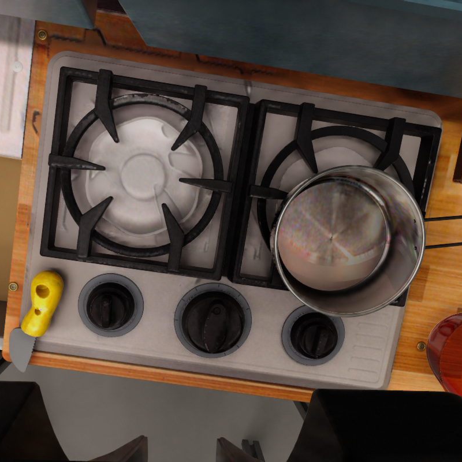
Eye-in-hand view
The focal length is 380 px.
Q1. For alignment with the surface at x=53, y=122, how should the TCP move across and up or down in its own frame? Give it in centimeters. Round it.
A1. left: 10, then up: 10

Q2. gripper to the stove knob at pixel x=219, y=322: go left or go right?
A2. right

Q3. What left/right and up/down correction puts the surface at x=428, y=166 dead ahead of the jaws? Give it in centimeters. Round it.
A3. right: 18, then up: 7

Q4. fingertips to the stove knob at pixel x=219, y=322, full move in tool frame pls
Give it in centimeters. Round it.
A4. right: 2, then down: 4, then forward: 14

